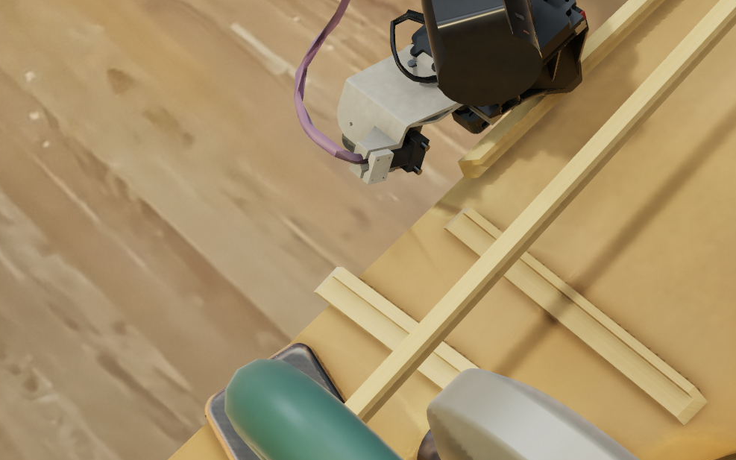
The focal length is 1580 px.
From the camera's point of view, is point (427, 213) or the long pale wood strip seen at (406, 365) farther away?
Looks like point (427, 213).
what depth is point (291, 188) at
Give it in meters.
About 2.14 m from the camera.
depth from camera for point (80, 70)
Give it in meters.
About 2.36 m.
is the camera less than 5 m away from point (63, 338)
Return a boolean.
True
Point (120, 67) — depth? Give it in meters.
The camera is 2.34 m from point (120, 67).
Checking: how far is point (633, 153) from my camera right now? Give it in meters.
It's roughly 1.06 m from the lens.
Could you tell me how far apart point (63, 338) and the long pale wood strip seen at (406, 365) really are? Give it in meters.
Looks like 1.35 m.
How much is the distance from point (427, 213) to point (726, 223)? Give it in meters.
0.20 m
